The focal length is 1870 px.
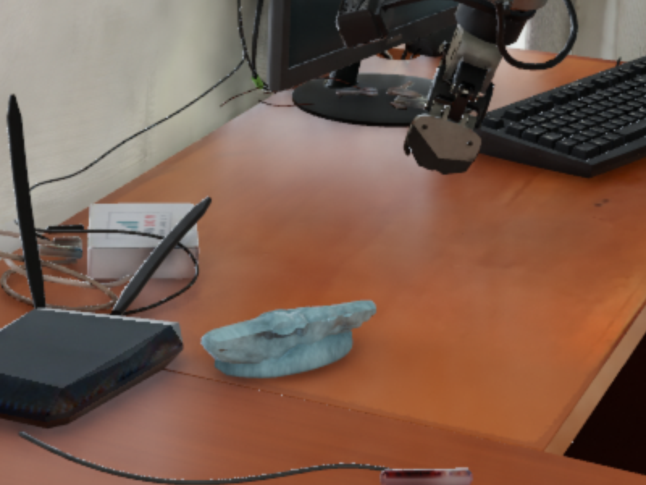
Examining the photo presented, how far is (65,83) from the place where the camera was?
65.93 inches

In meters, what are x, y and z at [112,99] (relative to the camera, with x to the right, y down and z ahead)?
(-0.199, -0.135, 1.760)

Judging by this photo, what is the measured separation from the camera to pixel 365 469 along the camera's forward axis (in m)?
1.249

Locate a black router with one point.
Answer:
(18, 371)

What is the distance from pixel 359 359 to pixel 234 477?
0.712 feet

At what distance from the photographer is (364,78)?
2.141 metres

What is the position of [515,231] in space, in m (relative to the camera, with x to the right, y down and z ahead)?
(0.172, -0.010, 1.700)

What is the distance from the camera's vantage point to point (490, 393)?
4.498 ft

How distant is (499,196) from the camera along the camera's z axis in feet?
5.883

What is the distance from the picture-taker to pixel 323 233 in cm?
167.6

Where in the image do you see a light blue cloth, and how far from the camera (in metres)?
(315, 328), 1.393 metres

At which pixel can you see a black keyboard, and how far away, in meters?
(606, 123), 1.939 meters

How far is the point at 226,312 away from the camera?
58.78 inches

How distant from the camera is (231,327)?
136.2cm
